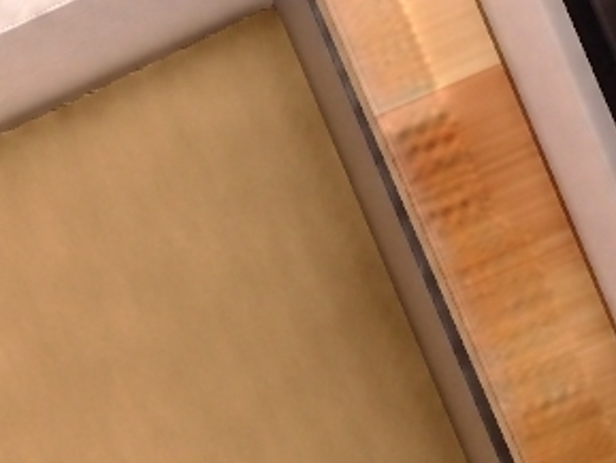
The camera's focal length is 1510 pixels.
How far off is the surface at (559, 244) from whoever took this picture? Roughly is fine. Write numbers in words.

Twenty-two centimetres

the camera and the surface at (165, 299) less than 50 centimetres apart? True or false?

True

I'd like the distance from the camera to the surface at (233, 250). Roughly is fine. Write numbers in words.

Thirty centimetres

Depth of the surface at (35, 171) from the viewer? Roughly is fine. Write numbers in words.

Thirty centimetres

